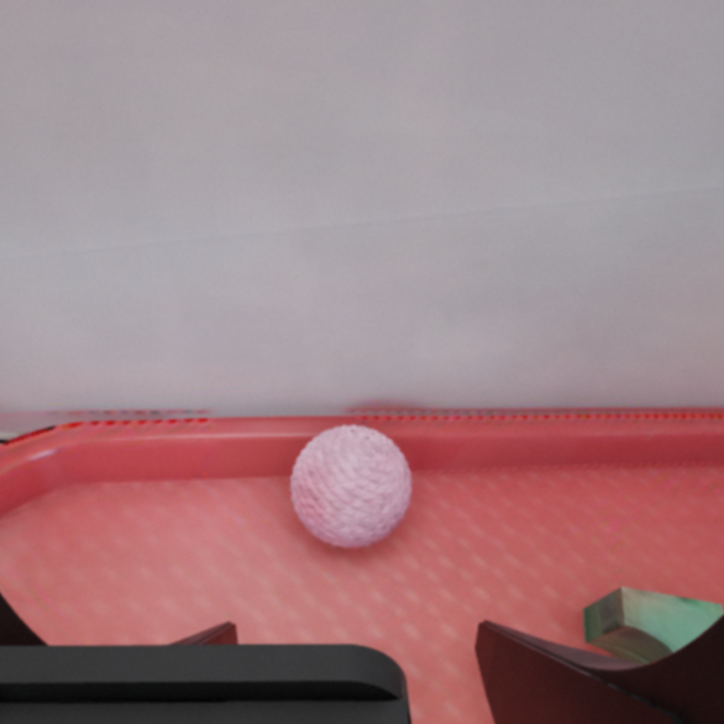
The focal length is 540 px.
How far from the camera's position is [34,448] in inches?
7.46

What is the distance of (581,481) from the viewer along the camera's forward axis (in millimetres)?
205

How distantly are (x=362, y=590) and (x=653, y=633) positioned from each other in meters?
0.09

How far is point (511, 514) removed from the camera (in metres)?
0.20

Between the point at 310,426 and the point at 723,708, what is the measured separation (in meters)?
0.15

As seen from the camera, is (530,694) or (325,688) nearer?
(325,688)

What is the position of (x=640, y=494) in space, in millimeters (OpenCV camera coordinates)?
(104, 51, 202)

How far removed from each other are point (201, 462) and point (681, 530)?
0.576ft

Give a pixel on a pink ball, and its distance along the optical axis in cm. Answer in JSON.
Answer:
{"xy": [327, 484], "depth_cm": 16.3}

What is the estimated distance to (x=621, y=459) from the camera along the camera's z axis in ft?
0.68

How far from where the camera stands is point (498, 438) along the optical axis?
19.9cm

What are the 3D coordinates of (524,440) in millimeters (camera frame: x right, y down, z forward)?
(60, 31, 200)

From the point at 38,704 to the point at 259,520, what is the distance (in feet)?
0.53

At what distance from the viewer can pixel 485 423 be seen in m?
0.20

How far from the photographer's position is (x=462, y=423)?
0.659ft

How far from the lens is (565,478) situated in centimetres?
20.5

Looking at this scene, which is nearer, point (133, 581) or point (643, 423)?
point (133, 581)
